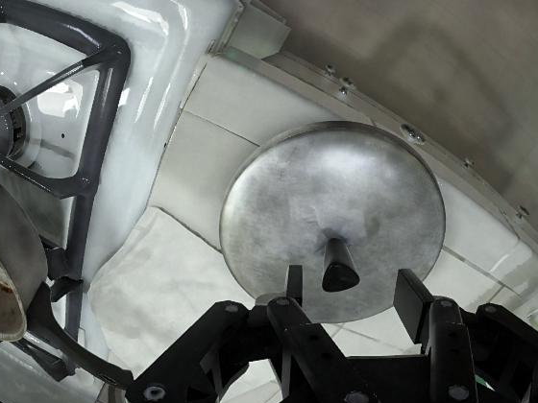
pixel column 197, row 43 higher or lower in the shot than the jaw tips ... higher
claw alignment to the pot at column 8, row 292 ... 32cm left and 6cm down
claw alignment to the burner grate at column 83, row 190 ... 19cm left and 4cm up
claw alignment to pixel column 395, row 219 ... 4cm right and 2cm up
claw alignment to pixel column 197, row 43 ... 9cm left and 13cm up
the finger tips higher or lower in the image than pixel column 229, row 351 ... higher
